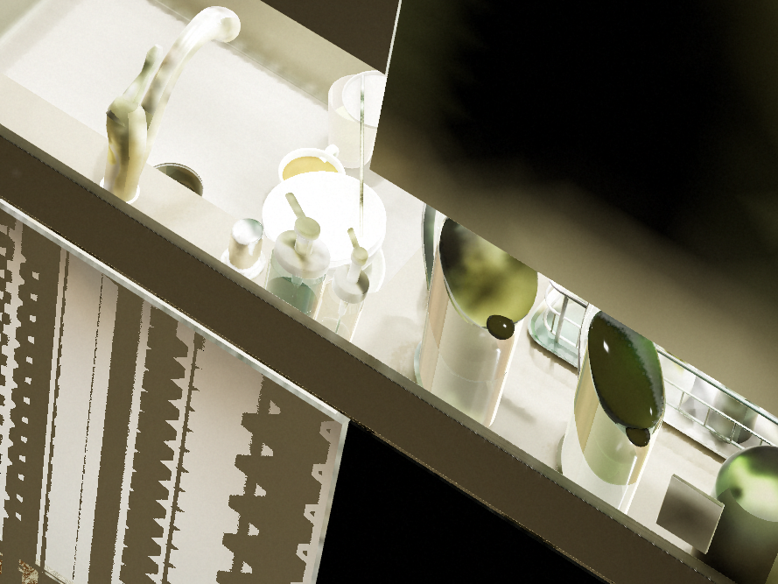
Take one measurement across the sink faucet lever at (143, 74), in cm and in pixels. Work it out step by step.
Real size: about 7.9 cm
Edge pixels: (130, 101), (158, 44)
Size in pixels = sqrt((158 - 130)^2 + (101 - 44)^2) = 64 px
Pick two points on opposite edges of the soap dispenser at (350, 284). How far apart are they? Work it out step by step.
Real size: about 4.7 cm
Edge pixels: (332, 278), (368, 290)
Size in pixels = sqrt((368 - 332)^2 + (290 - 278)^2) = 38 px
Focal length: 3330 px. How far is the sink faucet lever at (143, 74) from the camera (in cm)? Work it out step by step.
Depth = focal length * real size / size in pixels = 3330 * 7.9 / 64 = 411.0 cm
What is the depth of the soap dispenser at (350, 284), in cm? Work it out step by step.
Depth = focal length * real size / size in pixels = 3330 * 4.7 / 38 = 411.9 cm
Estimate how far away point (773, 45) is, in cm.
326.7
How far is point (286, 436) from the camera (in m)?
4.218
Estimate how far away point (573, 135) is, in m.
3.526
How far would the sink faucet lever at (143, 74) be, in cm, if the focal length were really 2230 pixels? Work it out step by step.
Depth = focal length * real size / size in pixels = 2230 * 7.9 / 64 = 275.3 cm
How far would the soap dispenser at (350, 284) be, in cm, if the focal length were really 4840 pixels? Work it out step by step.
Depth = focal length * real size / size in pixels = 4840 * 4.7 / 38 = 598.6 cm
